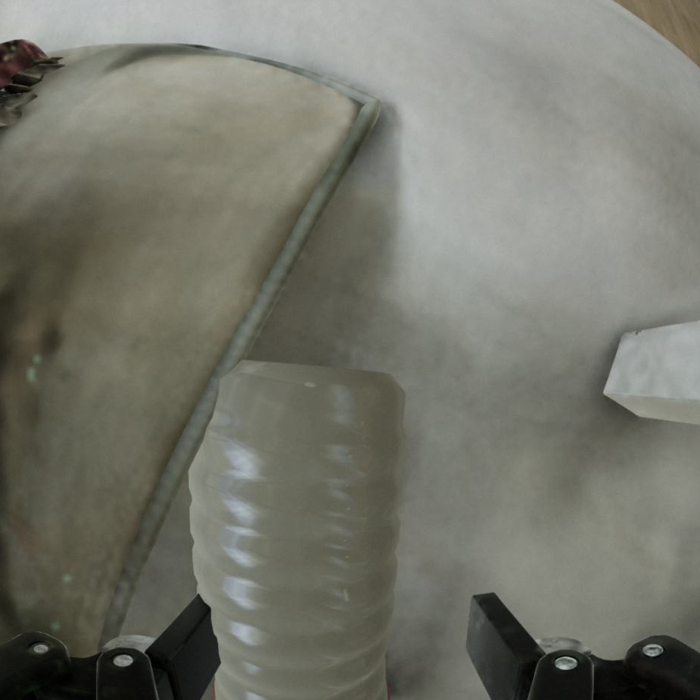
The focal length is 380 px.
Input: depth of the water bottle at (277, 624)
[centimetres] A rough figure will do. Digits only.
Output: 7
Input: depth of the surface at (524, 372)
[centimetres] A rough figure will do. Digits only.
Output: 15
Input: depth of the surface at (530, 497)
[centimetres] A rough figure will do. Digits only.
Output: 14
Input: depth of the surface at (353, 122)
[centimetres] A rough figure will do. Digits only.
Output: 10
